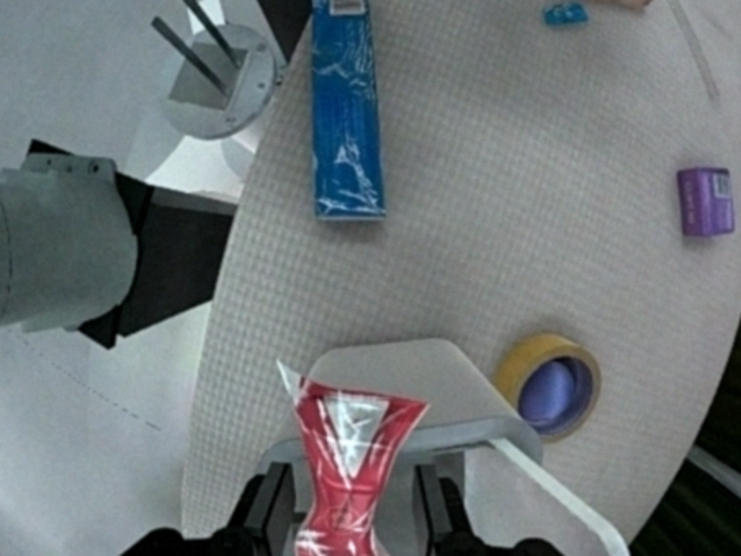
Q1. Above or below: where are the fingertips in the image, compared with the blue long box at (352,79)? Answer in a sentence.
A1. The fingertips appear below the blue long box at (352,79) in the image.

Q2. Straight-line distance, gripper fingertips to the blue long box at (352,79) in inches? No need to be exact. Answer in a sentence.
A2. The gap between the jaw tips and the blue long box at (352,79) is about 10 inches.

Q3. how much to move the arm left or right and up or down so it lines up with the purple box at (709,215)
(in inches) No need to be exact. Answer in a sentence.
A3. Before approaching the purple box at (709,215), the arm must first move 14 inches right and 5 inches up.

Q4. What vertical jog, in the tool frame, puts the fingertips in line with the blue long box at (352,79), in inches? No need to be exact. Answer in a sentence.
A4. The up/down offset of the blue long box at (352,79) from the tool axis, in gripper coordinates, is 8 inches up.

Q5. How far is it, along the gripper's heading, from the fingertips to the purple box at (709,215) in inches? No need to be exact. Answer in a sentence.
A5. Along the gripper's pointing direction, the purple box at (709,215) lies ahead of the fingertips by 7 inches.

